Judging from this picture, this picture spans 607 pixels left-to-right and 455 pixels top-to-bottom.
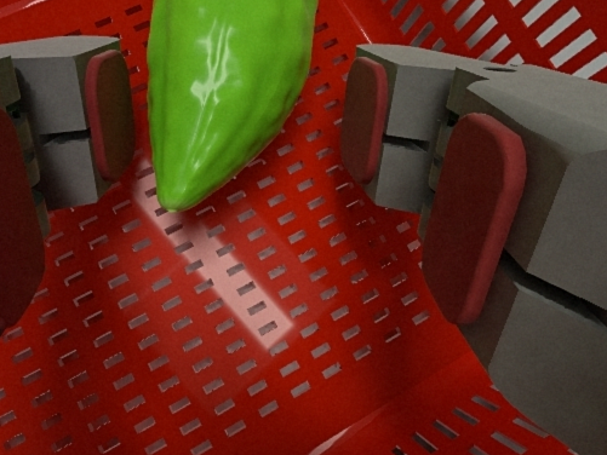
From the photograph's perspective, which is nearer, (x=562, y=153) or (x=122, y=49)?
(x=562, y=153)

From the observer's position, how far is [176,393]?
0.436ft

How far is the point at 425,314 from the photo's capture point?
0.511 ft

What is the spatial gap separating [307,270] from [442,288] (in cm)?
7.7

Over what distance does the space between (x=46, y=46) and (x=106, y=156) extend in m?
0.03

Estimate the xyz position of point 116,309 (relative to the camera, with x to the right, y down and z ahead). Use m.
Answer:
(-0.060, 0.026, 0.135)

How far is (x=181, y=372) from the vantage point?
0.14 m

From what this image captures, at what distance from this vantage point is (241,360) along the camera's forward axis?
5.46 inches

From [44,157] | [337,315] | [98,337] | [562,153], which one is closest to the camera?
[562,153]

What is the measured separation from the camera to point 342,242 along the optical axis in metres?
0.15

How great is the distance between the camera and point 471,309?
67mm

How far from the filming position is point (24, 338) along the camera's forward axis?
0.13 meters

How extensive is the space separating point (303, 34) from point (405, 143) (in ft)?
0.14

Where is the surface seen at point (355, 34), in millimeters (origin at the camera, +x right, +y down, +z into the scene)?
(19, -73, 173)

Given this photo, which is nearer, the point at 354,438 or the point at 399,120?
the point at 399,120

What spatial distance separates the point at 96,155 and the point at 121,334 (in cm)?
6.0

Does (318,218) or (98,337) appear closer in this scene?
(98,337)

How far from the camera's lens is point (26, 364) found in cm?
12.7

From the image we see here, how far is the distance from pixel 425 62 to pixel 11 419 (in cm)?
15.5

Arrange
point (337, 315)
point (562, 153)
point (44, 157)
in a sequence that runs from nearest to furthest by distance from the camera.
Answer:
point (562, 153) → point (44, 157) → point (337, 315)

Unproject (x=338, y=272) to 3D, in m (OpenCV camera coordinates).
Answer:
(0.011, 0.016, 0.151)

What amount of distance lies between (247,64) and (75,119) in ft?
0.14

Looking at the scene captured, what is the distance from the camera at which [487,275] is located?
0.06 meters
